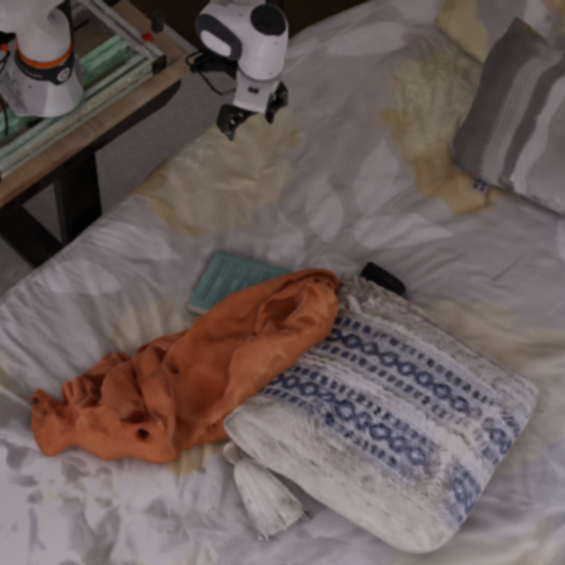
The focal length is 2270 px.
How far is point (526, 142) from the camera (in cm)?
474.2
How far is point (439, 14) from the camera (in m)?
5.068
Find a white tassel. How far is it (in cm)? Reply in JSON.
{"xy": [273, 506], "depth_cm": 438.7}
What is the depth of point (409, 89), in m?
4.956
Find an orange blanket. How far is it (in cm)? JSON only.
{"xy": [120, 415], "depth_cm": 442.7}
